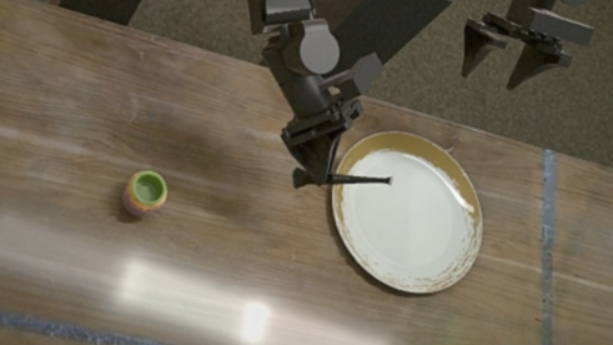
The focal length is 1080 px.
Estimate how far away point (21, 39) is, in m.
1.610
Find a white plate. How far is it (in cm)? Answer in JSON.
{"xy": [392, 220], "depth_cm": 169.7}
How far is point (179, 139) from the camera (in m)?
1.632
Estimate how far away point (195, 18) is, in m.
2.756
